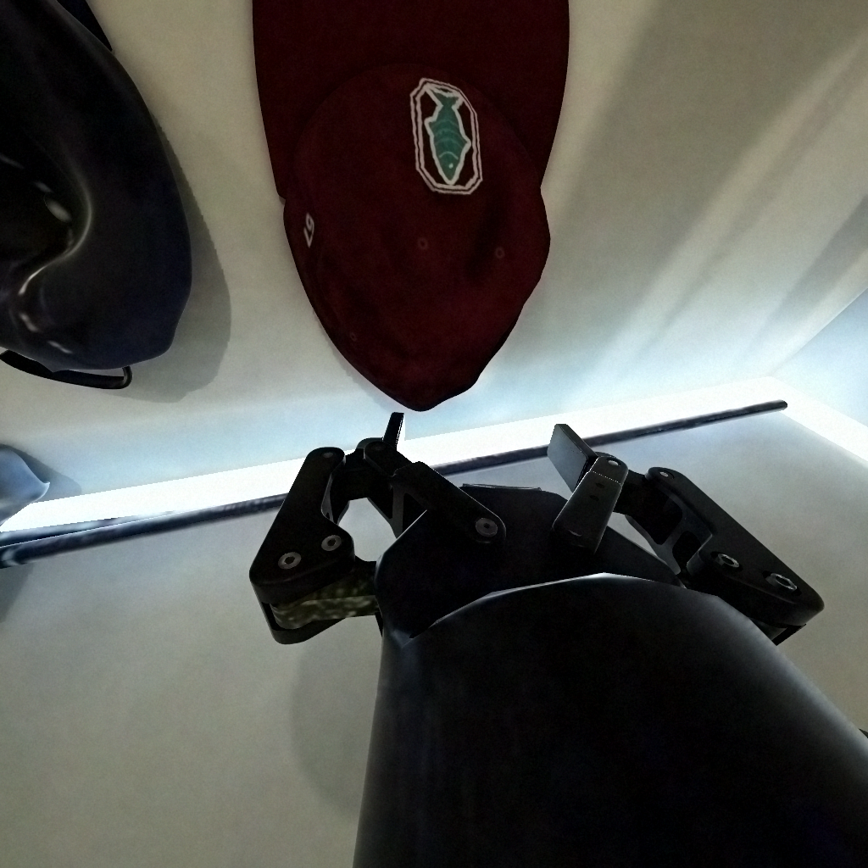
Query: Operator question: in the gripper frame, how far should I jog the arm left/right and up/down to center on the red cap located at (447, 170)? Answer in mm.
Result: 18 mm to the left, 132 mm up
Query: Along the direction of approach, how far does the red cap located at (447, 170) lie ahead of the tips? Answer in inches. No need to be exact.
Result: 2 in
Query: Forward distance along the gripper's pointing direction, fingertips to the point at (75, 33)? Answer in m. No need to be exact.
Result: 0.01 m
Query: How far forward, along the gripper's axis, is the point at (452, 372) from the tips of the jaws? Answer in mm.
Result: 45 mm
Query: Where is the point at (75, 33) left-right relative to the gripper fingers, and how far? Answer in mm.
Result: 163 mm to the left
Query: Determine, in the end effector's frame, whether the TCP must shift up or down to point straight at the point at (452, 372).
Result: Up
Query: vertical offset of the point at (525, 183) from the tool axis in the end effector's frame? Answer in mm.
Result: 129 mm up
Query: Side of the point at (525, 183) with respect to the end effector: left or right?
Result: Right
